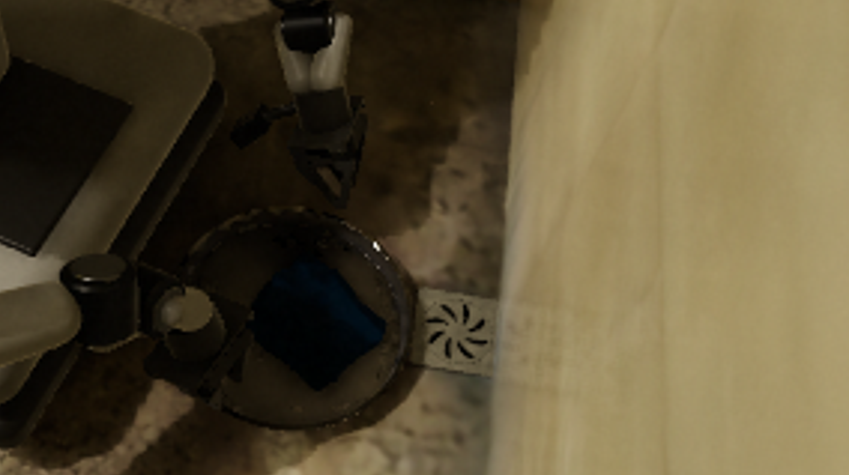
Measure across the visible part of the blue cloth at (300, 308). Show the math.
Actual span ≈ 13.3 cm
Opposite edges: (272, 279), (352, 364)
Span in the image = √((352 - 272)² + (364 - 279)²) = 117 px
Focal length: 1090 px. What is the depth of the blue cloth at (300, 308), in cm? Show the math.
Depth = focal length × actual span / span in the image = 1090 × 13.3 / 117 = 123.9 cm
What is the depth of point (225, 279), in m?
1.25
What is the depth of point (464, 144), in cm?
136.4
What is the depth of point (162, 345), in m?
1.05
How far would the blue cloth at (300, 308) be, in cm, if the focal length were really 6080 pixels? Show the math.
Depth = focal length × actual span / span in the image = 6080 × 13.3 / 117 = 691.1 cm
